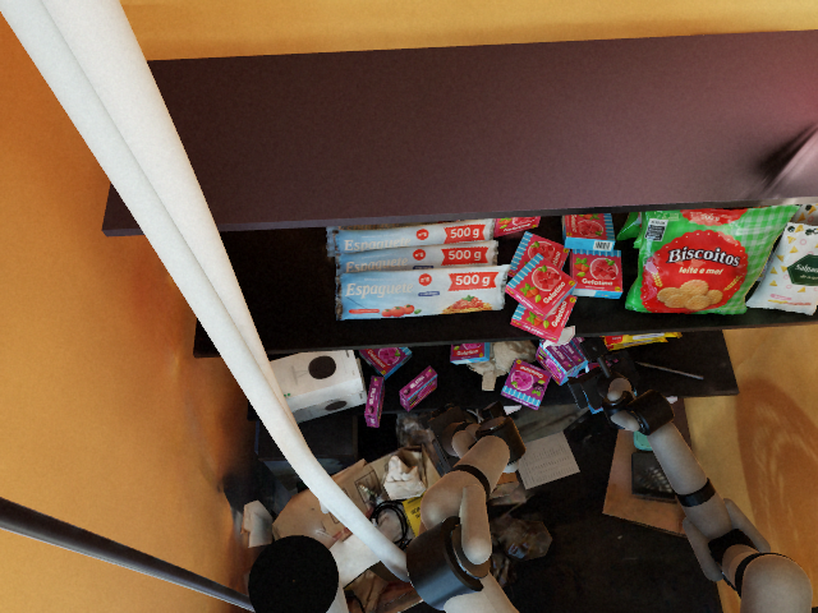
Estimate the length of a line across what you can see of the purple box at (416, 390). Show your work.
Physical size ≈ 10.7 cm
Edge pixels: (401, 403), (437, 373)
Apparent size = √((437 − 401)² + (403 − 373)²) = 47 px
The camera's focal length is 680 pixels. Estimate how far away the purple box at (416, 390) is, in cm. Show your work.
Depth = focal length × physical size / apparent size = 680 × 10.7 / 47 = 154.8 cm
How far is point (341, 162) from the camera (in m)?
0.899
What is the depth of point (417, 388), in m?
1.473
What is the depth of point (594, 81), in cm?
95.6
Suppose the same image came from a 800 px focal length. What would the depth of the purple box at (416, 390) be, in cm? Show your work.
Depth = focal length × physical size / apparent size = 800 × 10.7 / 47 = 182.1 cm
